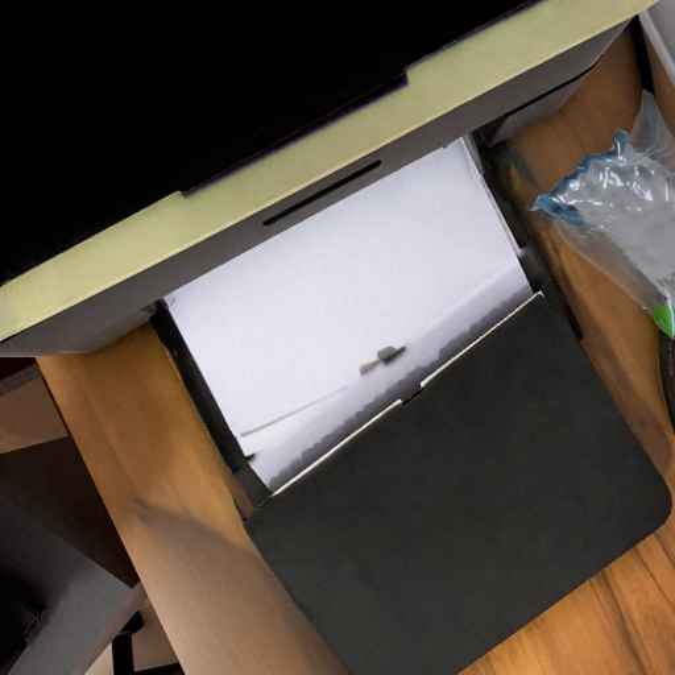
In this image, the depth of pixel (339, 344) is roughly 442 mm.
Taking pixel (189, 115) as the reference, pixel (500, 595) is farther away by 111 mm.
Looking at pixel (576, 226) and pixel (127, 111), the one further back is pixel (576, 226).
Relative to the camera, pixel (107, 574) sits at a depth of 452 mm.
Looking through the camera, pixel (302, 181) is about 304 mm away.
